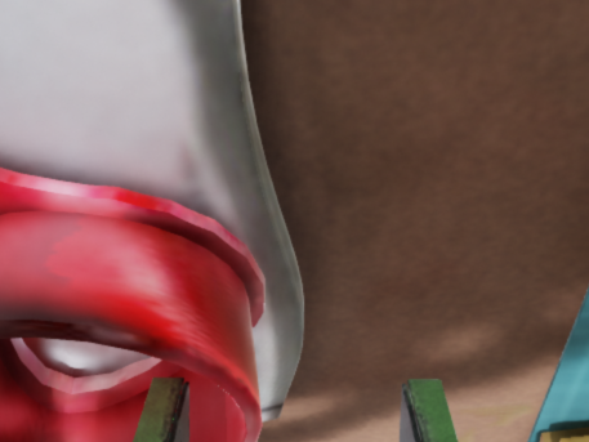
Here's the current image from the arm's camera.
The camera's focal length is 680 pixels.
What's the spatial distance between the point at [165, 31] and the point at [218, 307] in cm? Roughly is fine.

About 6 cm.

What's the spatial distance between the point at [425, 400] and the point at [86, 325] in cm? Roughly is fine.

About 7 cm.

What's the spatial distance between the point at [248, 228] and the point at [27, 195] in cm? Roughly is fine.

About 5 cm.

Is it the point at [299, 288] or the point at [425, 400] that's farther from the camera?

The point at [299, 288].

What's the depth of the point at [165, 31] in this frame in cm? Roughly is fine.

About 14 cm.

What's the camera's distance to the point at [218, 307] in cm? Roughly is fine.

About 15 cm.

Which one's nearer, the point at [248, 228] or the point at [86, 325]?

The point at [86, 325].

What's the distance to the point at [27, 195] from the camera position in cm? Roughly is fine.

About 15 cm.

